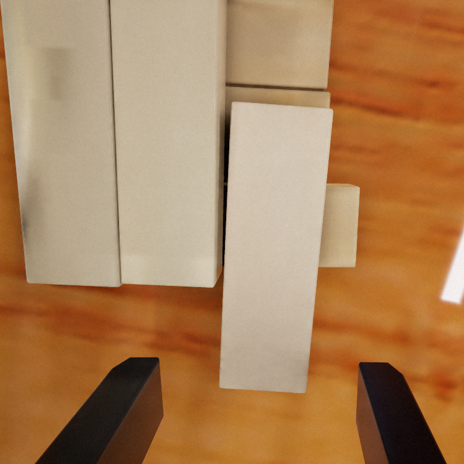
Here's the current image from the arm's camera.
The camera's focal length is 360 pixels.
[INFO] width (the long block near 263,342): 2.4cm
[INFO] the long block near 263,342 longest dimension: 7.4cm
